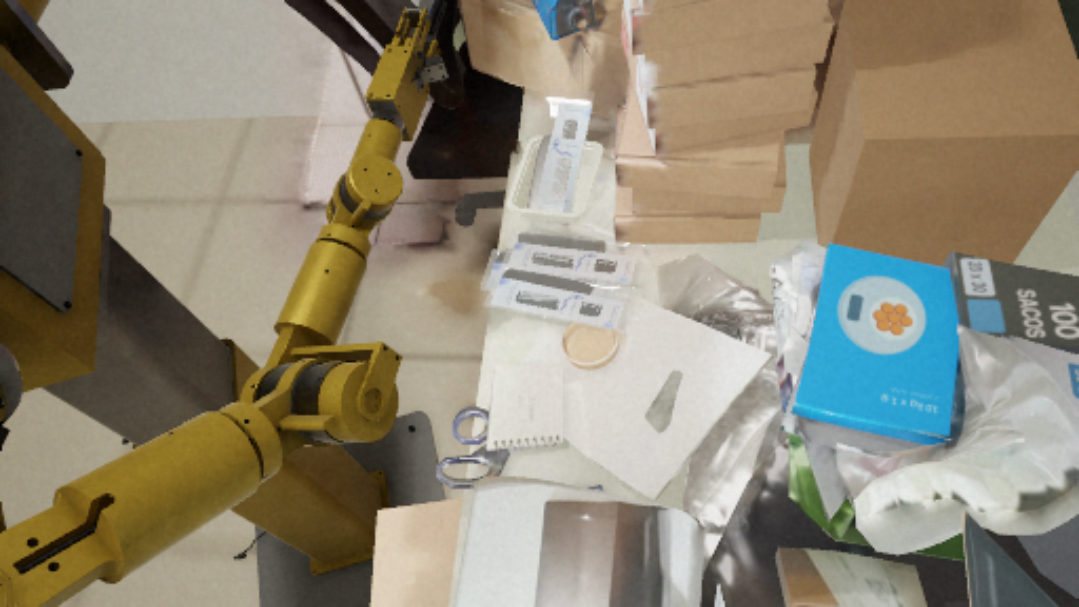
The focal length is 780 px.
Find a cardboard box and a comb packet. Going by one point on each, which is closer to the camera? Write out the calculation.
Cardboard box: at (694, 68), depth ≈ 89.3 cm
Comb packet: at (572, 253), depth ≈ 117.1 cm
Compare the depths: 89.3 < 117.1
Closer to the camera: cardboard box
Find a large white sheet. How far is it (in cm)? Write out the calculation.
Location: (599, 428)
Edges: (586, 455), (695, 321)
Apparent span = √((695 - 586)² + (455 - 321)²) = 173 px
True span ≈ 22.7 cm
Depth = focal length × true span / apparent span = 780 × 22.7 / 173 = 102.3 cm
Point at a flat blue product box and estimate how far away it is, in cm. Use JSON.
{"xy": [903, 348], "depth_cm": 80.9}
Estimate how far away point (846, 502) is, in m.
0.78
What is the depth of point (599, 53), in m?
1.23
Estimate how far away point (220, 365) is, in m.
1.15
